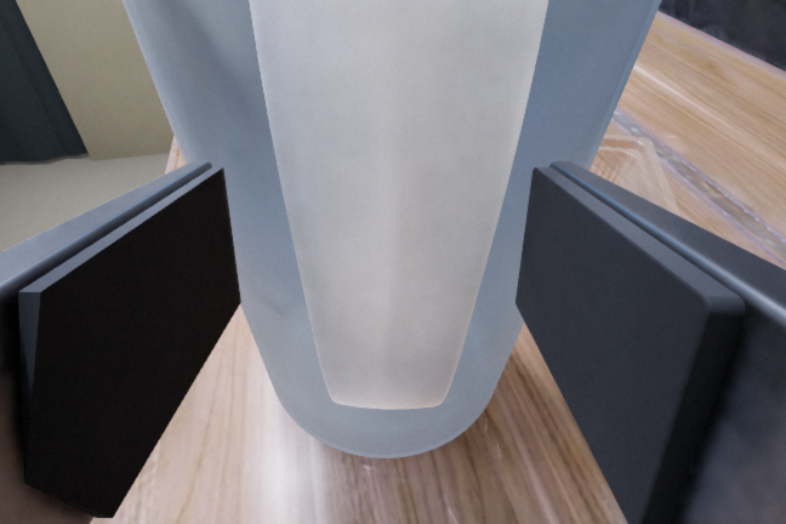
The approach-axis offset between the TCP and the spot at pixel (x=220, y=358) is 0.151 m.
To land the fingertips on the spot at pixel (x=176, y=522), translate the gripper 0.095 m to the left, 0.168 m down and 0.065 m forward.
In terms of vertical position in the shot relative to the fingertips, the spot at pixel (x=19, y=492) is further down.
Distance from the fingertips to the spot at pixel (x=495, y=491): 0.190 m.
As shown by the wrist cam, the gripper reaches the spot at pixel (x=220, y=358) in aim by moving down.
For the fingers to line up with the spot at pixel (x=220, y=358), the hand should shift 0.098 m to the left.
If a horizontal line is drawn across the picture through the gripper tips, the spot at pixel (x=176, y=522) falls below it.
